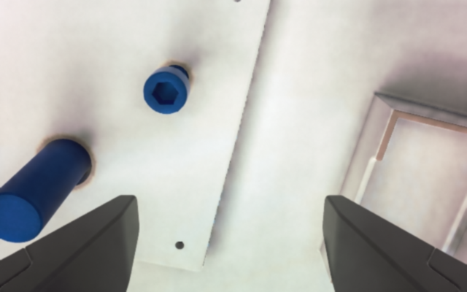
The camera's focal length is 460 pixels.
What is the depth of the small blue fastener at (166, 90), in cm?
13.7
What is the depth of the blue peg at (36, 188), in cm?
12.8
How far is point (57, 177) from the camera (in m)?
0.135
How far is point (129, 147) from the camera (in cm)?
15.7
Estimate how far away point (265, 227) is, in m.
0.178
